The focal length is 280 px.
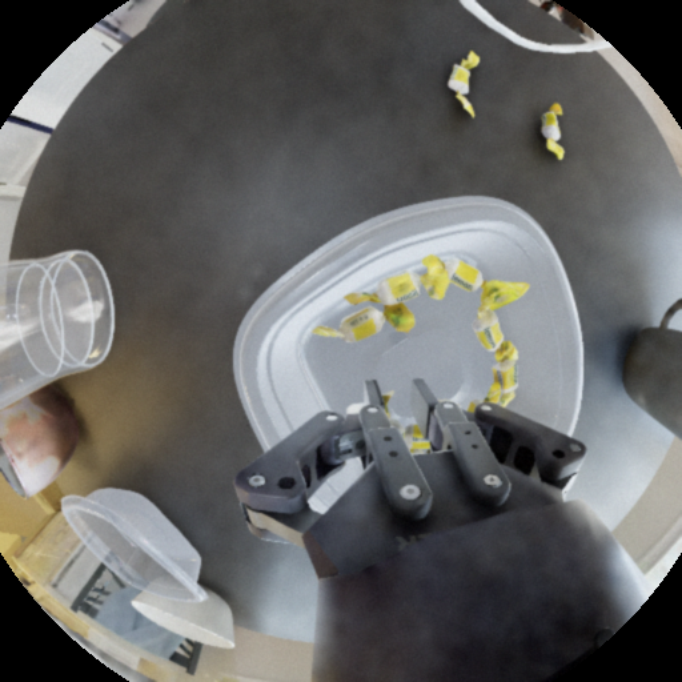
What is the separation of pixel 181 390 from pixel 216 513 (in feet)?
0.426

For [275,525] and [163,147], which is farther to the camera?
[163,147]

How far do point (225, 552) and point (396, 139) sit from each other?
398mm

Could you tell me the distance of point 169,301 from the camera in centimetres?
15.6

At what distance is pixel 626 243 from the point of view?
139 millimetres

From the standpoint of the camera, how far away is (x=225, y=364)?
16.6cm

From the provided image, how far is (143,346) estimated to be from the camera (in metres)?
0.164

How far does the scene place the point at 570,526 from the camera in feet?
0.090

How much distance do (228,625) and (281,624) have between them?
0.143 metres

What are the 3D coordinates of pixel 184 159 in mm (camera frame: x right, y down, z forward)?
(-101, -118, 132)

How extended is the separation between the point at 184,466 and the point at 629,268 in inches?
16.93

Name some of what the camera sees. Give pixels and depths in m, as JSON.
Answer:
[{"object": "yellow candy", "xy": [401, 315], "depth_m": 0.145}, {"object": "empty clear container", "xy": [135, 545], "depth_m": 0.230}, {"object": "sweet", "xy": [461, 73], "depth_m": 0.109}]

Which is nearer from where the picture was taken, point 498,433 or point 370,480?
point 370,480

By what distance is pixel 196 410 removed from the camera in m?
0.176

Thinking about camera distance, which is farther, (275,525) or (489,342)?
(489,342)

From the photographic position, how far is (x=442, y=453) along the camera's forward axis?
9.1 centimetres

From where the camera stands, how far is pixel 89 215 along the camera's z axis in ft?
0.449

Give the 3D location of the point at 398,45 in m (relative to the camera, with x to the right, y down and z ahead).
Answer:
(0.040, -0.203, 0.109)
